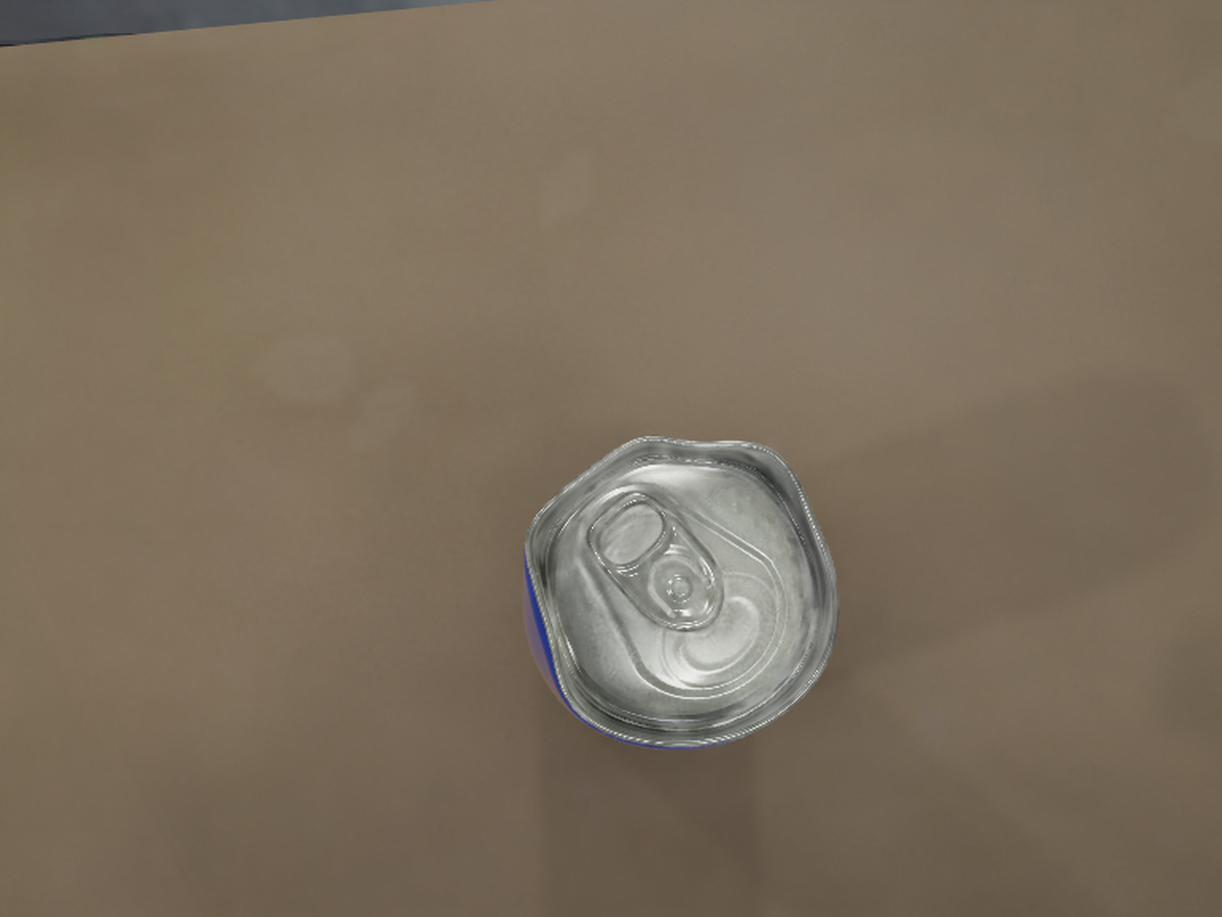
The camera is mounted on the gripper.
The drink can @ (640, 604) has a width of 5 cm.
